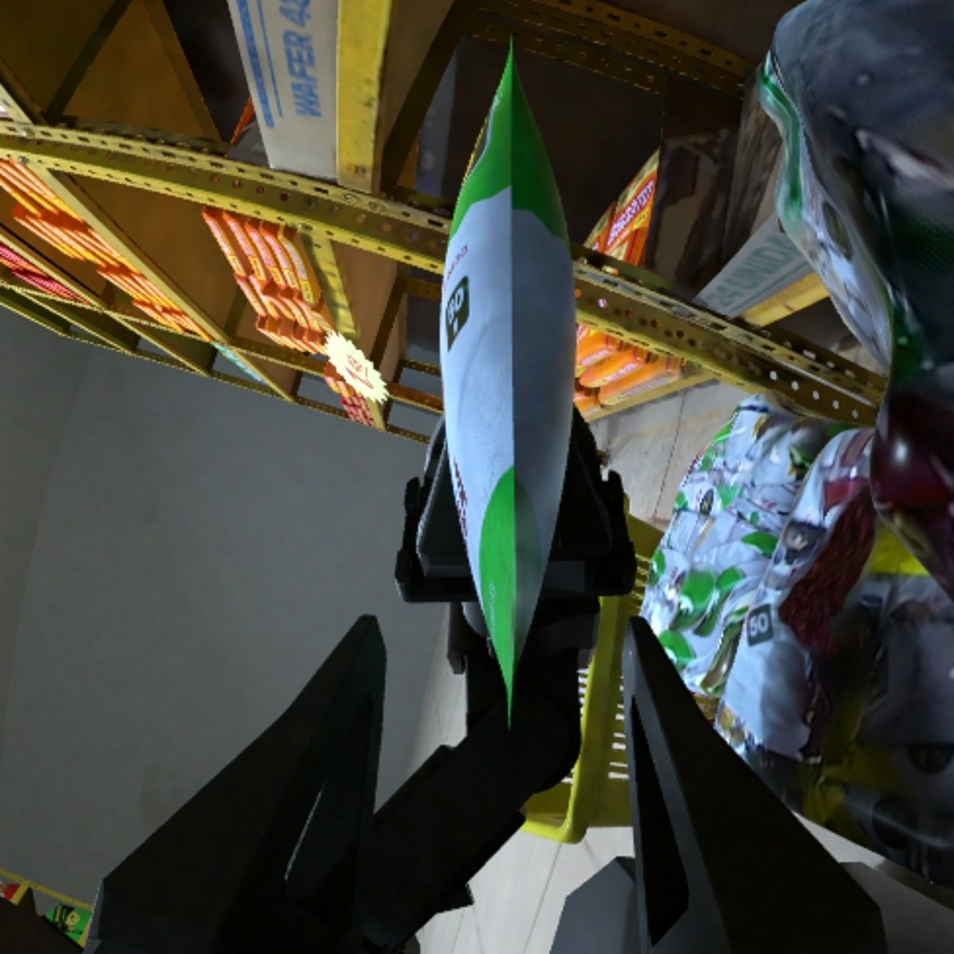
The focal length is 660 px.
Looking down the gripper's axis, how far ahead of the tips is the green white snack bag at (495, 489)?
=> About 1.4 cm, forward only.
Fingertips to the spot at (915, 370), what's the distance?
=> About 16.6 cm.
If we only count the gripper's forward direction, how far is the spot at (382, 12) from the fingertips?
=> It's 27.5 cm.
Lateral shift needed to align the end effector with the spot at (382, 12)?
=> 7.1 cm left, approximately.
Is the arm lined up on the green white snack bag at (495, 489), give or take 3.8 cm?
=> Yes
